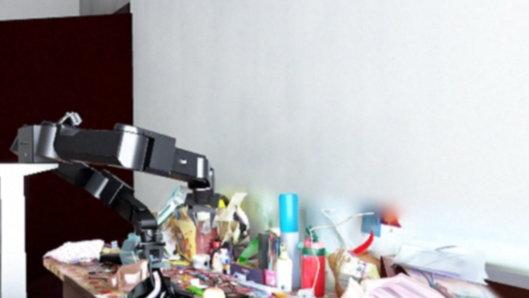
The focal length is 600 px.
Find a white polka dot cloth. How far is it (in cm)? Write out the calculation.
Position in the image: (74, 256)
Edge pixels: (45, 254), (101, 250)
Span in pixels = sqrt((101 - 45)^2 + (254 - 250)^2) = 56 px
Real span: about 23.1 cm
Distance = focal length * real span / span in pixels = 600 * 23.1 / 56 = 247.5 cm
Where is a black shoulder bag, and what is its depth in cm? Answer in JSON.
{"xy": [162, 286], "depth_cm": 170.9}
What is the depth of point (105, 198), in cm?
229.3
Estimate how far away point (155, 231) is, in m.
2.14
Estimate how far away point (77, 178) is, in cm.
226.9
